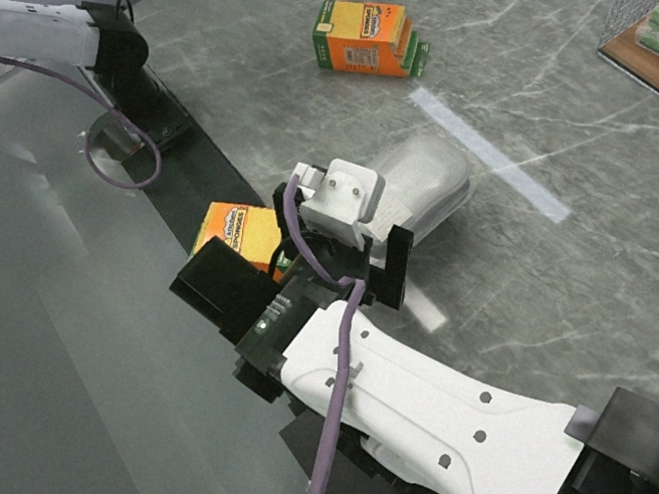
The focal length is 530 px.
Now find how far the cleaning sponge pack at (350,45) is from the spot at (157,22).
~37.5 cm
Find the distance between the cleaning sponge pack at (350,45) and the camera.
Maybe 75.0 cm.
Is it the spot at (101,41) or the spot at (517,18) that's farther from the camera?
It's the spot at (517,18).
